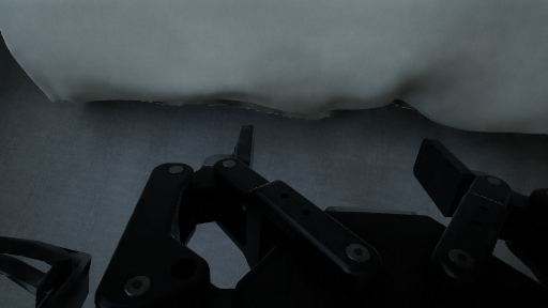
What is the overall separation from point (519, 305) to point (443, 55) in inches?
5.17

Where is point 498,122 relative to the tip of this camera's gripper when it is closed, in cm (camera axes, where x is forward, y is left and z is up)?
(1.8, -10.4, 1.0)

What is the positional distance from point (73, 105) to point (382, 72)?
0.776ft

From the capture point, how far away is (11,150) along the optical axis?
0.801ft

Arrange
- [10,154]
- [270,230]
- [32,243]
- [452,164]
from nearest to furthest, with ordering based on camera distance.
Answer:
[32,243]
[270,230]
[452,164]
[10,154]

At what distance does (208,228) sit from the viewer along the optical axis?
0.757 feet

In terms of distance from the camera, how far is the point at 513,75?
17.4 centimetres

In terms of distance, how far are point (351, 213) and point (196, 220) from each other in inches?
2.18

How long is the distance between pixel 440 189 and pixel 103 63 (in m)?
0.184

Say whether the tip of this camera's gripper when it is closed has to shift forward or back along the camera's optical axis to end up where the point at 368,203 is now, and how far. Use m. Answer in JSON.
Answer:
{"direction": "forward", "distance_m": 0.066}

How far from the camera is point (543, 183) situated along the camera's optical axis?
25.8 cm

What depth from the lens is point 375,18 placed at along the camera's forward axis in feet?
0.526

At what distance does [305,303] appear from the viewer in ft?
0.227

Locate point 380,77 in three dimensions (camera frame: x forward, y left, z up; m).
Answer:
(0.171, -0.058, 0.042)

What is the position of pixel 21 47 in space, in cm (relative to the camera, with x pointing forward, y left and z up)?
(18.3, 14.7, 6.2)

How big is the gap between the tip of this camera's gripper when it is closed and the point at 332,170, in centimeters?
7.6

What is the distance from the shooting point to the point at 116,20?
0.533ft

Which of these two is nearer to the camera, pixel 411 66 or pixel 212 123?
pixel 411 66

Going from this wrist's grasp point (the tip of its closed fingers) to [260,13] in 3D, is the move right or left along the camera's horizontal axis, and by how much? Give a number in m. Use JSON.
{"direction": "left", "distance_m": 0.040}

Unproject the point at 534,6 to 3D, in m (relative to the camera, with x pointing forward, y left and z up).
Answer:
(0.161, -0.134, 0.076)

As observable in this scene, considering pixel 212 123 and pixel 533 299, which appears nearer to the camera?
pixel 533 299

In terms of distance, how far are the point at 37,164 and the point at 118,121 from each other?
0.068 metres

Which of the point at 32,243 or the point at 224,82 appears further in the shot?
the point at 224,82

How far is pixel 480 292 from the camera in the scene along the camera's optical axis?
0.245 ft

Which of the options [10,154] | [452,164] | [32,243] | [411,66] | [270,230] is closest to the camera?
[32,243]

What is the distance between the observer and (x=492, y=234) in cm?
8.5

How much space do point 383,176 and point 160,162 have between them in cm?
17.5
